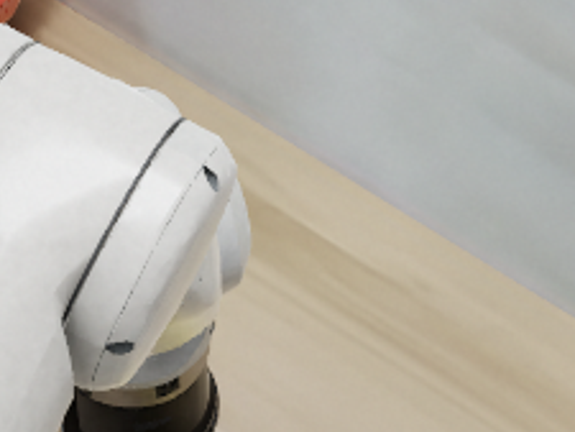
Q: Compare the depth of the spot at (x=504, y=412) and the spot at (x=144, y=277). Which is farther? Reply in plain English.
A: Seen from the camera, of the spot at (x=504, y=412) and the spot at (x=144, y=277) the further one is the spot at (x=504, y=412).
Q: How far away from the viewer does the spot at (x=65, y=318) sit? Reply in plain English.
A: In this image, the depth of the spot at (x=65, y=318) is roughly 0.97 m.
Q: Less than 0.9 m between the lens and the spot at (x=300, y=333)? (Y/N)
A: N
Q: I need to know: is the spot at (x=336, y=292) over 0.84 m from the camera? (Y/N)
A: Y
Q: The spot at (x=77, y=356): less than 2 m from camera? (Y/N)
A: Y
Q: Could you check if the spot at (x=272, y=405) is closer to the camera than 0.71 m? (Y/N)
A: N
